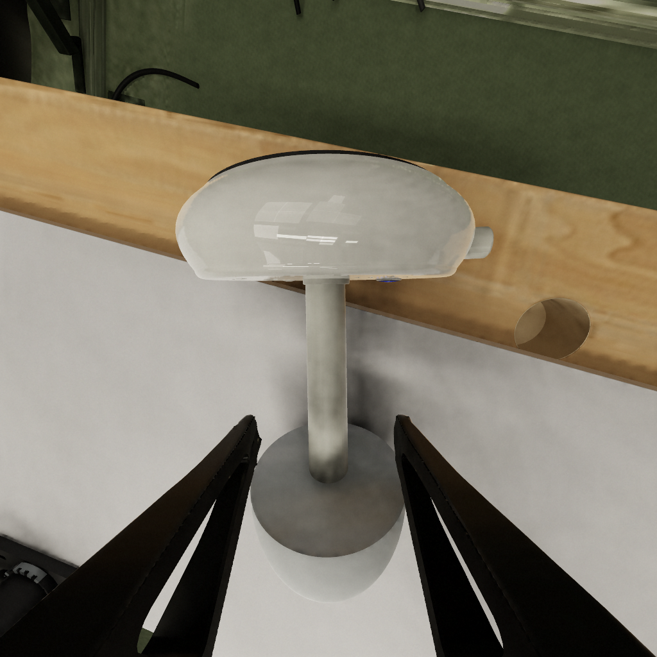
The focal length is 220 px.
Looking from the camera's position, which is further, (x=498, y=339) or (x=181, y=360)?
(x=181, y=360)

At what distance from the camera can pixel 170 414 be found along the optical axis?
0.654 feet

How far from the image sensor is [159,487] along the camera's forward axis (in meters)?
0.225

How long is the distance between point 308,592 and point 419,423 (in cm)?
11.2

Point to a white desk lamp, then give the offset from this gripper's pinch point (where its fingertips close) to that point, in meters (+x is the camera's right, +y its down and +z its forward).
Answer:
(333, 525), offset (0.003, 0.046, 0.001)

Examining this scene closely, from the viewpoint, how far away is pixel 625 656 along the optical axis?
0.031 metres

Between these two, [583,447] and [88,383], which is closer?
[583,447]

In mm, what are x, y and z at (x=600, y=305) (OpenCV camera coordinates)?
(183, -15, 146)

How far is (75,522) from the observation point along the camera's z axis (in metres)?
0.263

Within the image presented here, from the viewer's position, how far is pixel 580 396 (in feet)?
0.463

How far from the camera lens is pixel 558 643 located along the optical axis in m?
0.033

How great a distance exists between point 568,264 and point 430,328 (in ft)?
0.326

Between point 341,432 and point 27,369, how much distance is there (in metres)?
0.321

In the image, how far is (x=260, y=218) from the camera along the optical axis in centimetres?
4.9

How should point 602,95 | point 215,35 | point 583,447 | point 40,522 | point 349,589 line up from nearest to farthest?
point 349,589, point 583,447, point 40,522, point 602,95, point 215,35

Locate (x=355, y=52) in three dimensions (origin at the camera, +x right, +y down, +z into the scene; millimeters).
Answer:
(71, -720, 566)

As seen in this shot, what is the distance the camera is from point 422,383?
15.5cm

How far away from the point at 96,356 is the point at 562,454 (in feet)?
1.254
